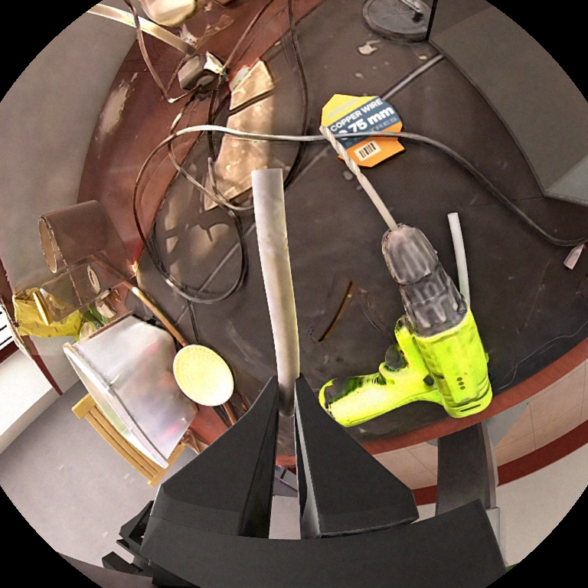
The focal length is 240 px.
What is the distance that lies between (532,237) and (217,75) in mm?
287

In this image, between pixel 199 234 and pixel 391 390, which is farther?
pixel 199 234

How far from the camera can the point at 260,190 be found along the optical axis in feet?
0.201

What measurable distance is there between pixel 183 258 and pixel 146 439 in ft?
0.863

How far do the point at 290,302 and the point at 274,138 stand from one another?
136 mm

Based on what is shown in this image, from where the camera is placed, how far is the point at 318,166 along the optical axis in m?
0.165

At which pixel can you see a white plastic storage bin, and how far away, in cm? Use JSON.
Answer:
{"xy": [125, 378], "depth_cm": 22.9}

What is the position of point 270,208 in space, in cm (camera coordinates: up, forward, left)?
(2.3, 6.3, 0.6)

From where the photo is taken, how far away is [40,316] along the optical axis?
318 millimetres

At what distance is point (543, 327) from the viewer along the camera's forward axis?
14.0 cm

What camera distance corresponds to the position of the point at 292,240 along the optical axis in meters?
0.200

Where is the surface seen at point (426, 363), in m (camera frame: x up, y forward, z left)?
(-0.053, 0.161, -0.102)

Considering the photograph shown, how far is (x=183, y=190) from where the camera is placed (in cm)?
21.5

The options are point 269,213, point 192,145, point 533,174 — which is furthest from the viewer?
point 192,145

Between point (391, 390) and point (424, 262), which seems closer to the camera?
point (424, 262)

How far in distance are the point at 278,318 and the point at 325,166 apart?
137mm

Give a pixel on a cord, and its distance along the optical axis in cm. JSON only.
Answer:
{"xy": [208, 127], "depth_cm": 14.3}

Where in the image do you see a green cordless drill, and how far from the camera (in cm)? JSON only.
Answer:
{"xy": [449, 344], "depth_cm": 13.5}

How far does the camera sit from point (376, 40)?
0.327ft

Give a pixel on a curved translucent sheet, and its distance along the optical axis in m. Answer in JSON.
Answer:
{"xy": [86, 240], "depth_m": 0.238}

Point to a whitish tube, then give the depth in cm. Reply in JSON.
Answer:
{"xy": [265, 187], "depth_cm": 6.1}

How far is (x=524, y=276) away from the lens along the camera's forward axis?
13.6 centimetres
